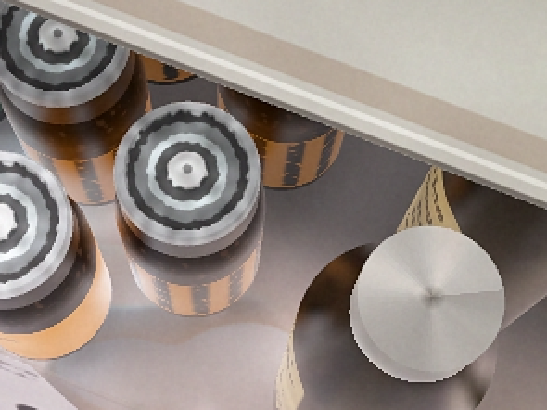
(1) Tell me the distance from the camera to the surface at (60, 149). Measure in mm. Digits only.
Solution: 385
(2) Let me know the depth of the surface at (427, 255). Measure in mm. Digits only.
Solution: 257
(3) What is the direct line distance between the surface at (427, 255) and the surface at (312, 180) (mm)? Digits only.
Solution: 197
(4) Estimate how far from the lens the surface at (312, 180) is. Measure in mm. Digits only.
Solution: 451
(5) For this image, is the surface at (36, 127) less than 620mm away from the camera? Reply YES or NO.
Solution: YES
(6) Guess how far the surface at (52, 277) is from the lens. Measure in mm. Digits only.
Solution: 345
